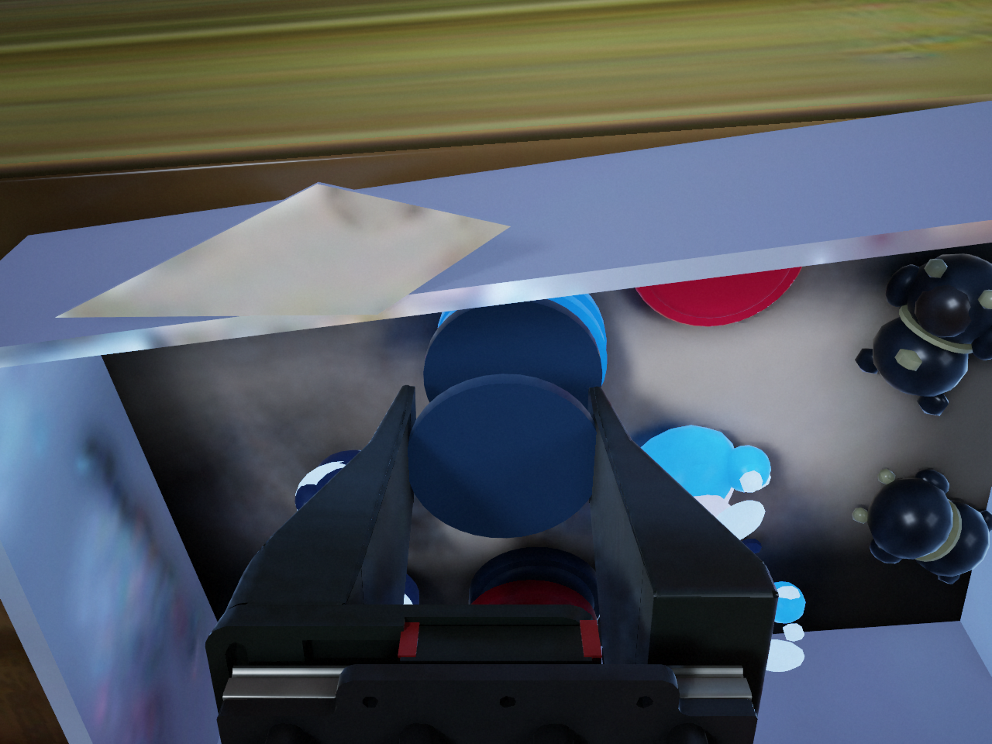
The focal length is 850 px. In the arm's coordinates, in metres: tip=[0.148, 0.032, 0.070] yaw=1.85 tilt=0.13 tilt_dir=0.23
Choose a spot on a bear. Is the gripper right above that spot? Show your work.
Bear: at (949, 547)
Going straight down, the gripper lands at: (503, 412)
Gap right in the image ~ 0.130 m
Gap up in the image ~ -0.047 m
Image right, in the arm's axes = (cos(yaw), sin(yaw)) = (cos(1.85), sin(1.85)) = (-0.276, 0.961)
Image up, in the arm's axes = (-sin(yaw), cos(yaw)) = (-0.961, -0.276)
Move = gap right * image right + gap up * image up = 0.130 * (-0.276, 0.961) + (-0.047) * (-0.961, -0.276) = (0.009, 0.138) m
New position = tip + move = (0.148, 0.032) + (0.009, 0.138) = (0.157, 0.170) m
Length of the move = sqrt(0.009**2 + 0.138**2) = 0.138 m
Lined up (within 0.02 m)? 0.138 >= 0.02, so no
